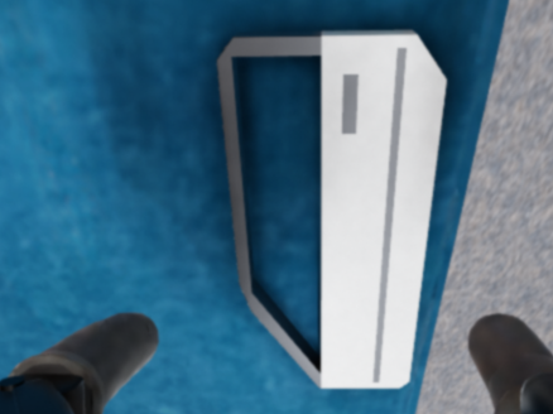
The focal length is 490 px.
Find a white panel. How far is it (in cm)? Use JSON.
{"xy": [357, 134], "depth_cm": 16.9}
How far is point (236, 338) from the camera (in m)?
0.231
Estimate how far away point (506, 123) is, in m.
0.909
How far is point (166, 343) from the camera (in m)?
0.233
